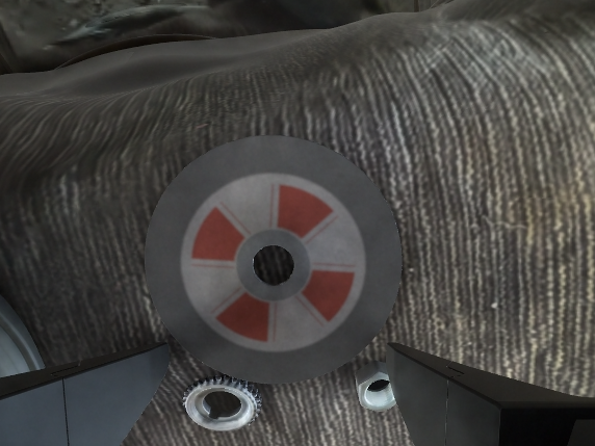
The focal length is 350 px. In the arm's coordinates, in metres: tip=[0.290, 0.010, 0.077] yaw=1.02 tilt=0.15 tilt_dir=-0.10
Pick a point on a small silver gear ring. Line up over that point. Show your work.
Small silver gear ring: at (234, 407)
Going straight down, the gripper lands at: (277, 343)
Gap right in the picture ≈ -0.021 m
Gap up in the picture ≈ -0.035 m
Picture right, in the arm's axes = (cos(yaw), sin(yaw)) = (cos(1.02), sin(1.02)) = (0.523, 0.852)
Picture up, in the arm's axes = (-sin(yaw), cos(yaw)) = (-0.852, 0.523)
Move = gap right × picture right + gap up × picture up = -0.021 × (0.523, 0.852) + (-0.035) × (-0.852, 0.523) = (0.019, -0.036) m
Target = tip + move = (0.290, 0.010) + (0.019, -0.036) = (0.309, -0.026) m
Distance to move = √(0.019² + (-0.036)²) = 0.041 m
Lined up already (within 0.02 m)? 0.041 ≥ 0.02, so no
